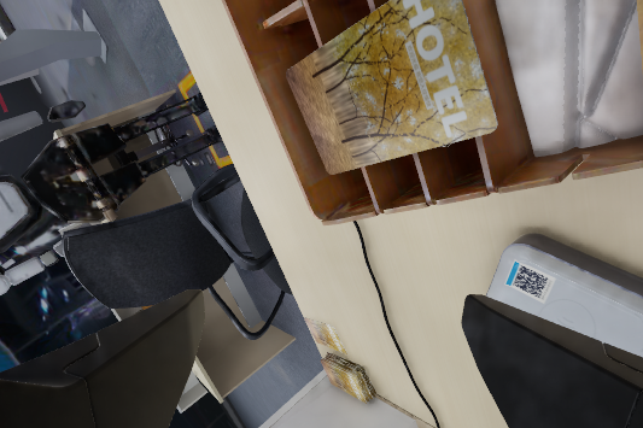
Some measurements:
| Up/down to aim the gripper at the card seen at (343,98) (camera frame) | up |
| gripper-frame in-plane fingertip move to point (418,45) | 3 centimeters right and 8 centimeters up |
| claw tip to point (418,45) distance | 10 centimeters |
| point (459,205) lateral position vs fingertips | 11 centimeters right |
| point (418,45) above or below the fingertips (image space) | above |
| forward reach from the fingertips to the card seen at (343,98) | 8 centimeters |
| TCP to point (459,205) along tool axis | 19 centimeters |
